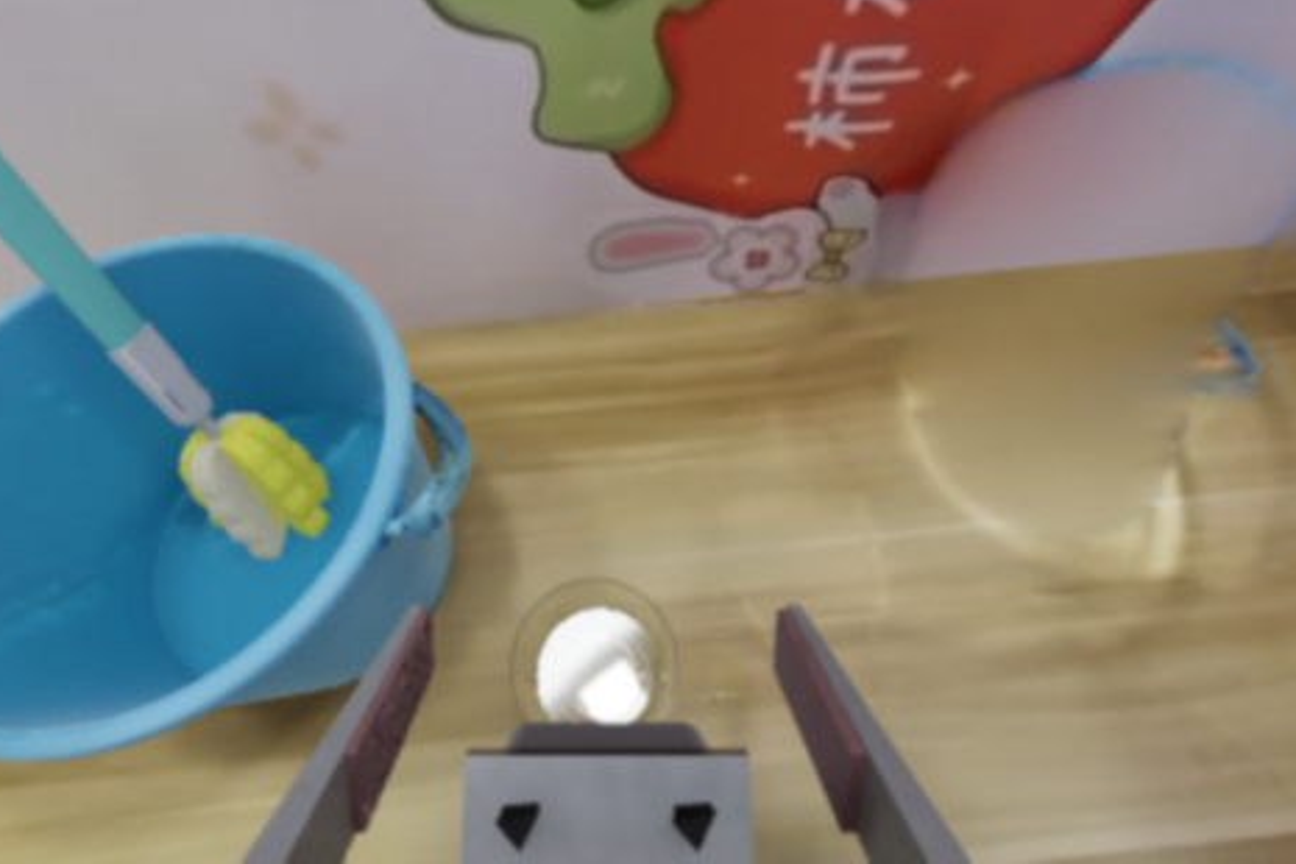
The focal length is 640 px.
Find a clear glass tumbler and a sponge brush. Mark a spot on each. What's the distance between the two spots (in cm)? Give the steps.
Clear glass tumbler: at (622, 659), depth ≈ 33.2 cm
Sponge brush: at (266, 472), depth ≈ 32.3 cm
Offset in the image plane ≈ 20.4 cm
Depth offset = 33.2 - 32.3 = 0.9 cm
Straight-line distance = √(offset in the image plane² + depth offset²) = √(20.4² + 0.9²) = 20.4 cm
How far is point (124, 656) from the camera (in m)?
0.30
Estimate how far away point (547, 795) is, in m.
0.06
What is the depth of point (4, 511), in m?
0.28
